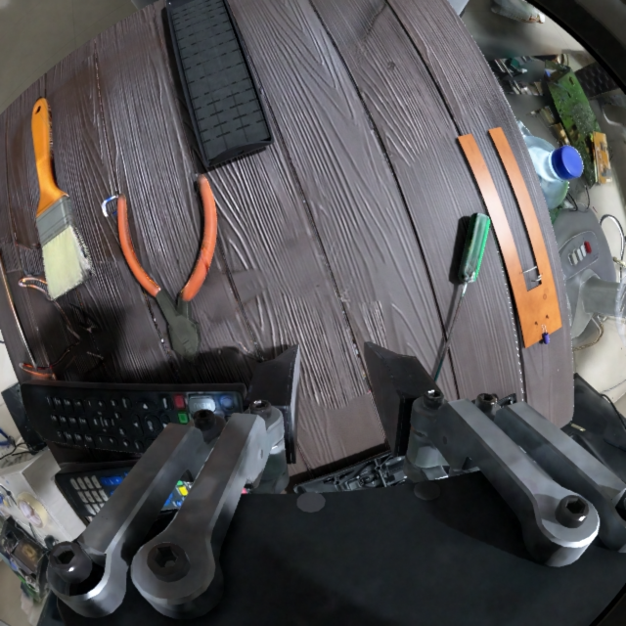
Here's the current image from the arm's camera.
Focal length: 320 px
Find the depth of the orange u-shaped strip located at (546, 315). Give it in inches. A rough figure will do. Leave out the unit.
7

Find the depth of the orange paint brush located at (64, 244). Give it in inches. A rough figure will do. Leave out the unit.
7

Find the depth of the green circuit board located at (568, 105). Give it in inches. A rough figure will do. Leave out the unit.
16

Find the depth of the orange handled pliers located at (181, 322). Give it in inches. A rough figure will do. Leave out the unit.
7

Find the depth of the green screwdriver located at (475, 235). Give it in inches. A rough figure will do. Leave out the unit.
7

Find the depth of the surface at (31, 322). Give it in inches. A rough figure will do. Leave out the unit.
7

